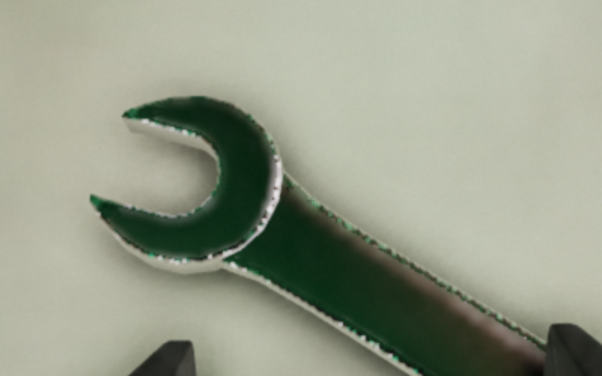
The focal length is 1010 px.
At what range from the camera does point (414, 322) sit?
12.2 centimetres

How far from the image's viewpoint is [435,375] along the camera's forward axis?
0.120m

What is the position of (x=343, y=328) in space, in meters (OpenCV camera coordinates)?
(0.005, 0.017, 0.123)

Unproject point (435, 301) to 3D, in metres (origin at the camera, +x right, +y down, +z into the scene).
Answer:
(0.016, 0.014, 0.123)

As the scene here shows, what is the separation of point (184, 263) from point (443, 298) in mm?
32

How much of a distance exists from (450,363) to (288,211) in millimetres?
27

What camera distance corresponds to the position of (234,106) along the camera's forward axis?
0.133 m

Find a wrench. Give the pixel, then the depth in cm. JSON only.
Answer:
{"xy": [458, 333], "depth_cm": 12.1}

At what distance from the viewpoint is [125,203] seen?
13.0cm

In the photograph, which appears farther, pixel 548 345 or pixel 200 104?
pixel 200 104

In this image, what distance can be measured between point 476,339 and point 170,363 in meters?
0.037

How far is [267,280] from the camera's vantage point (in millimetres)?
126

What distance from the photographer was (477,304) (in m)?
0.122

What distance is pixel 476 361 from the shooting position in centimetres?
12.0

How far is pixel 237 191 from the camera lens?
5.06 inches

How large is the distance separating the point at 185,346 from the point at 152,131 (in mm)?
35
